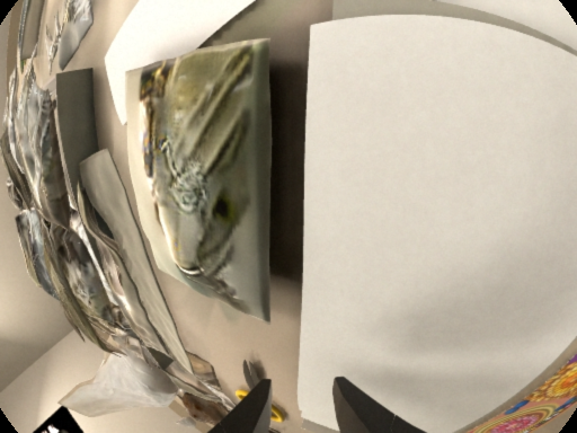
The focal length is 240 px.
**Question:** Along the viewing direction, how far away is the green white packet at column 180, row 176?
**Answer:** 3.1 inches.

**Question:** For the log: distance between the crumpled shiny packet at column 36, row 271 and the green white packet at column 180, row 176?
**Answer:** 11.9 inches.

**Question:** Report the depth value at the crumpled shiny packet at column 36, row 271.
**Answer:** 6.7 inches.

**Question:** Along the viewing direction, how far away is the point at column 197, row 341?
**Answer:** 8.6 inches.

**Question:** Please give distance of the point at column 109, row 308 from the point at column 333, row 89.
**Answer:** 12.1 inches.

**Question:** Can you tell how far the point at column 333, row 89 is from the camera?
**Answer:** 2.2 inches.

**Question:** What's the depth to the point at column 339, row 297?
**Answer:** 3.4 inches.

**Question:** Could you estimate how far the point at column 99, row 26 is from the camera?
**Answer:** 3.9 inches.

